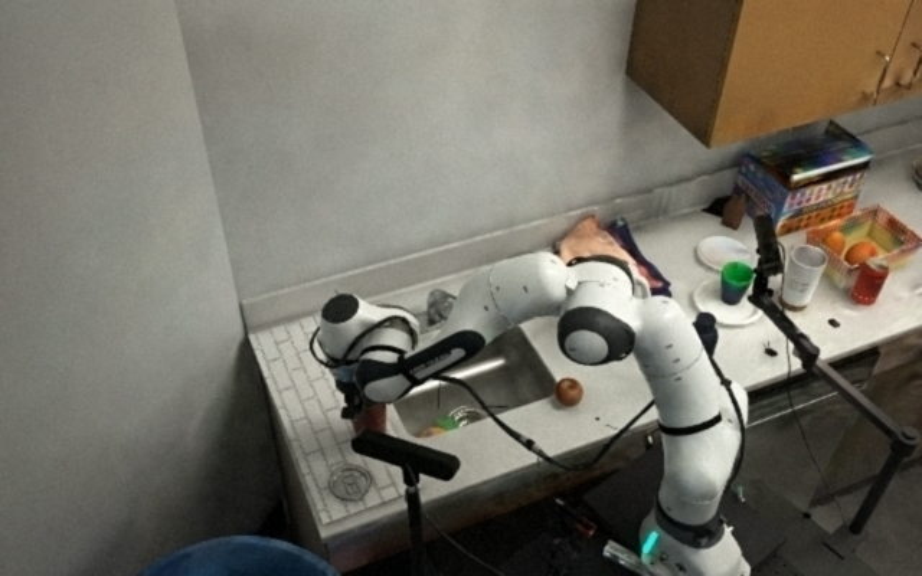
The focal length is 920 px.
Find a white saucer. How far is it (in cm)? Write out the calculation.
Location: (708, 252)
Opposite edges: (697, 253), (750, 253)
Span in pixels = 750 - 697 = 53 px
Physical span ≈ 14.4 cm
Distance from the camera = focal length × physical span / span in pixels = 920 × 14.4 / 53 = 250.0 cm
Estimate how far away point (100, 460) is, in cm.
187.1
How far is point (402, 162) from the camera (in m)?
2.128
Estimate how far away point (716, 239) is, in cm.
252.7
